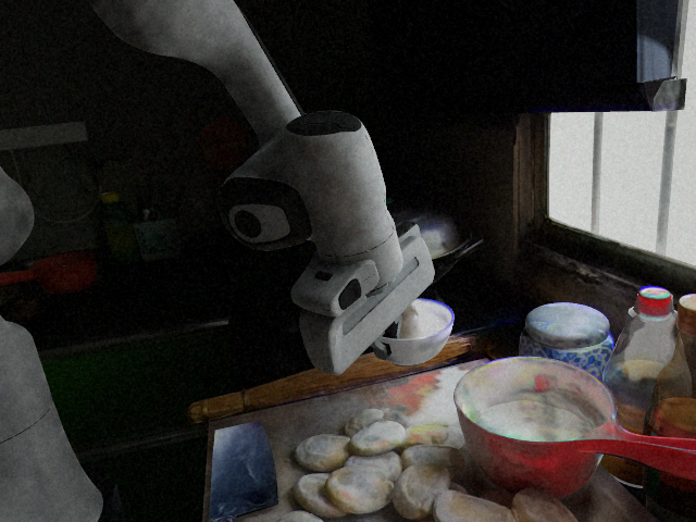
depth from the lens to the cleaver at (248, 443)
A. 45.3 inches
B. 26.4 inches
B.
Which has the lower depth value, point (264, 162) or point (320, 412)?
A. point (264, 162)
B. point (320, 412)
A.
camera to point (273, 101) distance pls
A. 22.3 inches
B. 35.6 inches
A.
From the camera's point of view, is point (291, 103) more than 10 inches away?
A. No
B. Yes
B.
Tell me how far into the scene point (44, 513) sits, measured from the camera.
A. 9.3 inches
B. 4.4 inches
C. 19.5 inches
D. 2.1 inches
C.
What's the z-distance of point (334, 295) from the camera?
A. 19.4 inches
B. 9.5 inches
A.
